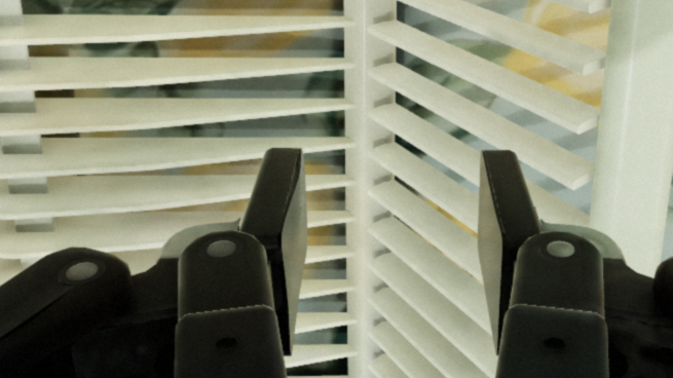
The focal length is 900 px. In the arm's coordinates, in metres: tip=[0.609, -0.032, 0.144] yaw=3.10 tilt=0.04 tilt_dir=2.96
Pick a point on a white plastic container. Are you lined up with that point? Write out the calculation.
White plastic container: at (404, 320)
Where the gripper would land: (377, 10)
Gap right in the image ≈ 0.010 m
Gap up in the image ≈ -0.109 m
Image right, in the arm's axes = (cos(yaw), sin(yaw)) = (cos(3.10), sin(3.10)) = (-0.999, 0.042)
Image up, in the arm's axes = (-sin(yaw), cos(yaw)) = (-0.042, -0.999)
Move = gap right · image right + gap up · image up = 0.010 · (-0.999, 0.042) + (-0.109) · (-0.042, -0.999) = (-0.005, 0.109) m
Goal = tip + move = (0.609, -0.032) + (-0.005, 0.109) = (0.604, 0.077) m
Distance to move = √((-0.005)² + 0.109²) = 0.109 m
Lined up (within 0.02 m)? 0.109 ≥ 0.02, so no
